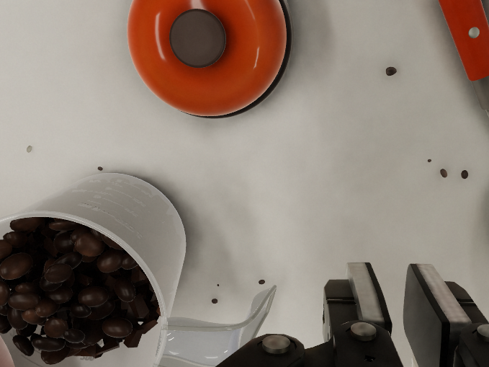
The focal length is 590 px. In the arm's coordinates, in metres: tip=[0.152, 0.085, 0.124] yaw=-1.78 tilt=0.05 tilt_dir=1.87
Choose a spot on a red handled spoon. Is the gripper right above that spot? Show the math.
Red handled spoon: at (470, 27)
Going straight down, the gripper lands at: (352, 181)
Offset right in the image ≈ 0.044 m
Offset up in the image ≈ 0.071 m
Image right, in the arm's axes = (cos(yaw), sin(yaw)) = (cos(-1.78), sin(-1.78)) = (-0.208, -0.978)
Image up, in the arm's axes = (-sin(yaw), cos(yaw)) = (0.978, -0.208)
Move = offset right · image right + offset up · image up = 0.044 · (-0.208, -0.978) + 0.071 · (0.978, -0.208) = (0.060, -0.058) m
Target = tip + move = (0.152, 0.085) + (0.060, -0.058) = (0.212, 0.027) m
Distance to move = √(0.060² + (-0.058)²) = 0.083 m
Lined up (within 0.02 m)? 0.083 ≥ 0.02, so no
